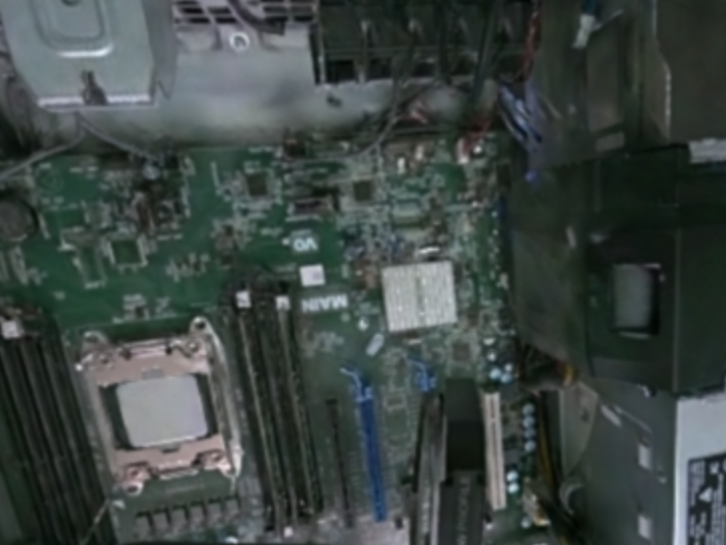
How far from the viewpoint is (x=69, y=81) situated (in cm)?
23.2

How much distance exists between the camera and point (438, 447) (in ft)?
0.385

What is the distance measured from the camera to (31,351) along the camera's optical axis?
0.317m

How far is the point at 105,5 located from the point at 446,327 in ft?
0.735

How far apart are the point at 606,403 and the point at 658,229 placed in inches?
4.33

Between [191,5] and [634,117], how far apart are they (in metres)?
0.215

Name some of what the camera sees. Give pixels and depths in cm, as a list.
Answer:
- silver cpu chip (169, 421): 32.0 cm

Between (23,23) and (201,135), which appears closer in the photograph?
(23,23)

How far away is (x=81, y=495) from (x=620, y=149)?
35.0cm

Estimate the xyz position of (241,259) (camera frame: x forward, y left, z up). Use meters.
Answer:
(0.322, 0.066, 0.005)

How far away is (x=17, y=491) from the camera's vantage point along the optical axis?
327 millimetres

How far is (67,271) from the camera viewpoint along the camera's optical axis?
31.7 cm

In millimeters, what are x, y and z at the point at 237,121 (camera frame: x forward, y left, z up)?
(324, 65, 81)

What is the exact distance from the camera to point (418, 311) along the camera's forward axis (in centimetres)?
32.1

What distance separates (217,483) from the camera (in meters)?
0.334

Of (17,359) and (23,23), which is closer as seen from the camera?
(23,23)

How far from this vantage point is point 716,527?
0.652ft
